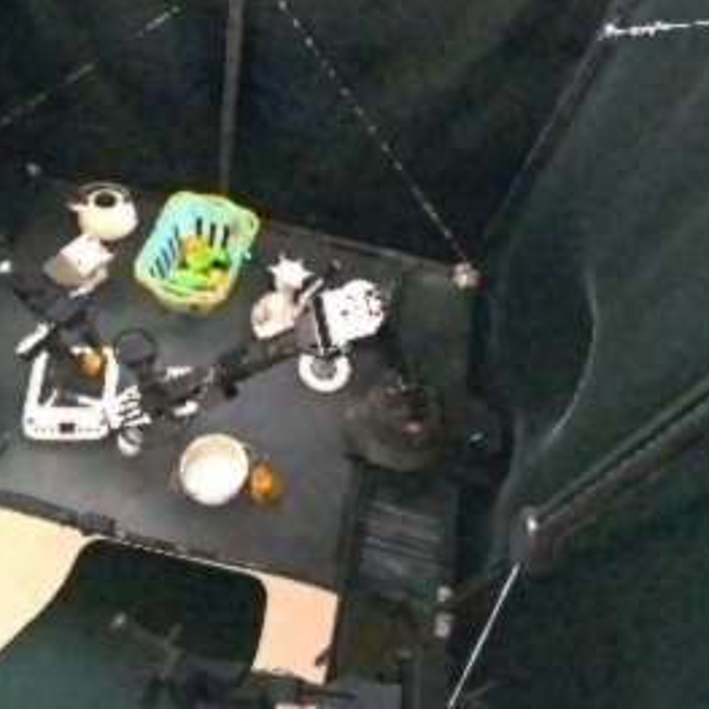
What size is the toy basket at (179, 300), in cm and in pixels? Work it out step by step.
Actual span ≈ 26.5 cm
Edges: (167, 307), (222, 196)
Apparent span = √((222 − 167)² + (307 − 196)²) = 124 px
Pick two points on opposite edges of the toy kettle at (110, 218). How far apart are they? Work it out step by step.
Actual span ≈ 14.0 cm
Edges: (87, 183), (123, 238)
Apparent span = √((123 − 87)² + (238 − 183)²) = 66 px
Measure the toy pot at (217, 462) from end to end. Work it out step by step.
Actual span ≈ 12.3 cm
Edges: (196, 501), (229, 436)
Apparent span = √((229 − 196)² + (501 − 436)²) = 73 px
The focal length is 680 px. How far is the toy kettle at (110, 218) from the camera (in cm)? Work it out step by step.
Depth = focal length × actual span ÷ apparent span = 680 × 14.0 ÷ 66 = 144.2 cm
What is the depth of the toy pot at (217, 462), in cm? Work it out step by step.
Depth = focal length × actual span ÷ apparent span = 680 × 12.3 ÷ 73 = 114.6 cm
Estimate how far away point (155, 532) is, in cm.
116.8
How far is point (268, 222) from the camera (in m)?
1.604
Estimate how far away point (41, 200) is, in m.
1.559
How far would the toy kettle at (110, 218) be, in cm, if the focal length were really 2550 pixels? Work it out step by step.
Depth = focal length × actual span ÷ apparent span = 2550 × 14.0 ÷ 66 = 540.9 cm
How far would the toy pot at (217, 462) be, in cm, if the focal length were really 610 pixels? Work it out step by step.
Depth = focal length × actual span ÷ apparent span = 610 × 12.3 ÷ 73 = 102.8 cm
